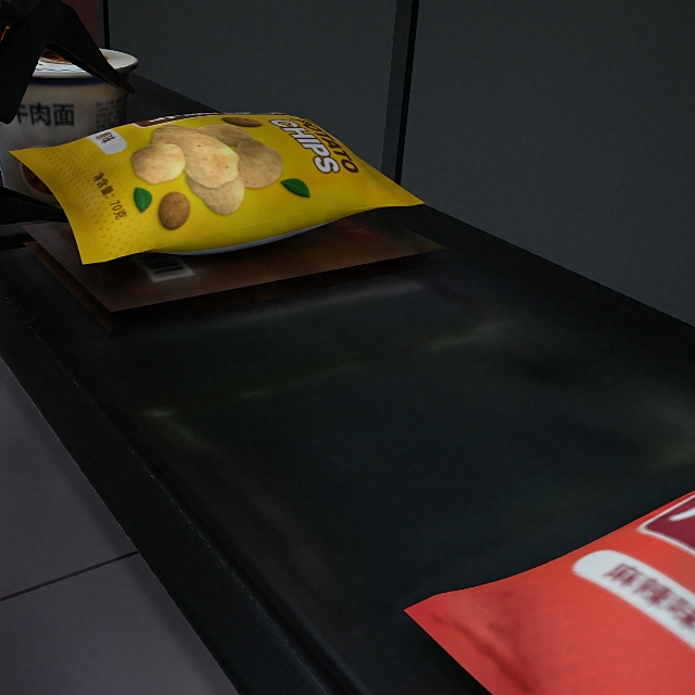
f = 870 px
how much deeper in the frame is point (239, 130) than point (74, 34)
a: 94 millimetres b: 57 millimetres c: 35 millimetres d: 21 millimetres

a

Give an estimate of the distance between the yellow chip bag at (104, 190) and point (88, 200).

12 millimetres

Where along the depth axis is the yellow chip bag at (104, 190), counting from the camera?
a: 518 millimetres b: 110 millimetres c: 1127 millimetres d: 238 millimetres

a

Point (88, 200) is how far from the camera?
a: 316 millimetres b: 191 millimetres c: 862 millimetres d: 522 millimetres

d

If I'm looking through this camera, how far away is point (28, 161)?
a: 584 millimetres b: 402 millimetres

a

